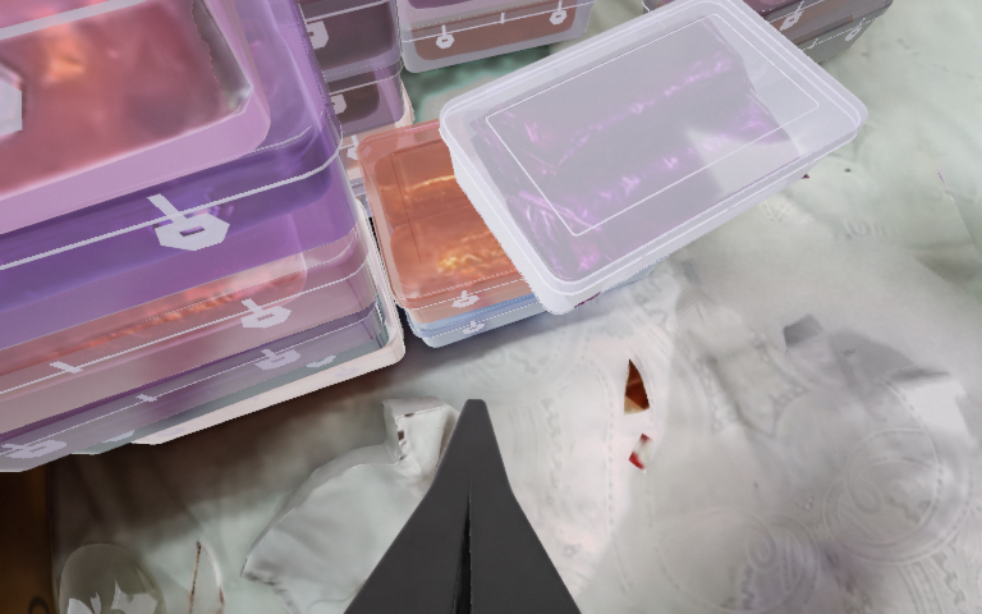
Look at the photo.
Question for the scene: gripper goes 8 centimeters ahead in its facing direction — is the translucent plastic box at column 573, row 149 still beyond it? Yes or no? Yes.
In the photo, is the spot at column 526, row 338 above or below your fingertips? The spot at column 526, row 338 appears above the fingertips in the photo.
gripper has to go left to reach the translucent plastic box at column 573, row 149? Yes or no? No.
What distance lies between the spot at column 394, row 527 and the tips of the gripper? From the end effector fingertips to the spot at column 394, row 527 it is 12.0 centimeters.
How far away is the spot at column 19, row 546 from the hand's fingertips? From the fingertips, the distance to the spot at column 19, row 546 comes to 24.1 centimeters.
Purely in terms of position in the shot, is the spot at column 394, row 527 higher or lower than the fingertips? In the shot, the spot at column 394, row 527 appears lower than the fingertips.
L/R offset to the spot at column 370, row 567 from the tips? I need to move sideways to line up with the spot at column 370, row 567, and the move is 5.0 centimeters to the left.
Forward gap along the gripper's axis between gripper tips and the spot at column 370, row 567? The along-axis distance from the fingertips to the spot at column 370, row 567 works out to 1.0 centimeters.
